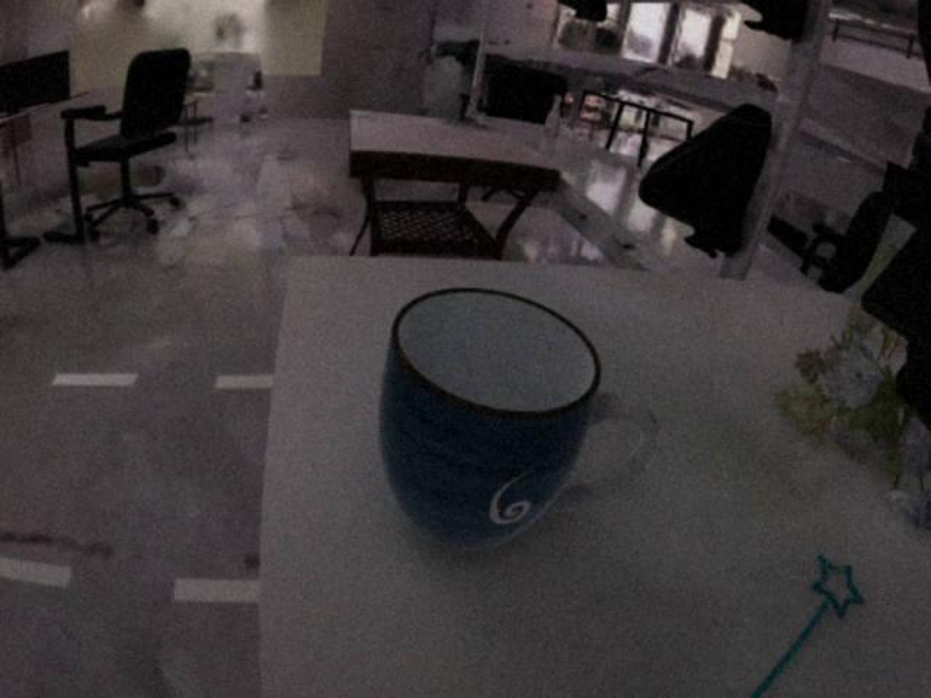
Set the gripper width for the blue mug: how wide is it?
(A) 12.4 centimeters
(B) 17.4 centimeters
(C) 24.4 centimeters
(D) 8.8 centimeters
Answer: (D) 8.8 centimeters
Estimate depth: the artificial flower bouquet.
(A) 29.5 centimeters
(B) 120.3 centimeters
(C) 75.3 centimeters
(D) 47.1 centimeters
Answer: (A) 29.5 centimeters
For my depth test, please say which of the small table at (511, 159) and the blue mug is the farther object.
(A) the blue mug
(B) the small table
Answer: (B) the small table
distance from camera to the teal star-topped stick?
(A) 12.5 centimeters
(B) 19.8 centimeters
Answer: (B) 19.8 centimeters
